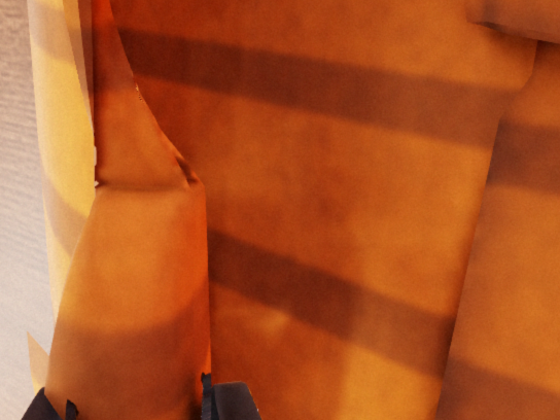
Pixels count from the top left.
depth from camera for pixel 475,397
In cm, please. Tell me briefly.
From the lens, pixel 475,397 is about 10.6 centimeters away.
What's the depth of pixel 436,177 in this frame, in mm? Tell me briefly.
The range from the camera to pixel 436,177 is 112 millimeters.
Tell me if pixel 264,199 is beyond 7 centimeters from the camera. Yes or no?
yes
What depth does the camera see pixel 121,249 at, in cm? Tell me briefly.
The camera is separated from pixel 121,249 by 8.9 centimeters.
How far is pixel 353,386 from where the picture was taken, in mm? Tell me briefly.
Pixel 353,386 lies at roughly 123 millimeters from the camera.
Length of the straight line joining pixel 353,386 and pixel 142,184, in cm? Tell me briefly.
The vector from pixel 353,386 to pixel 142,184 has a length of 4.2 centimeters.
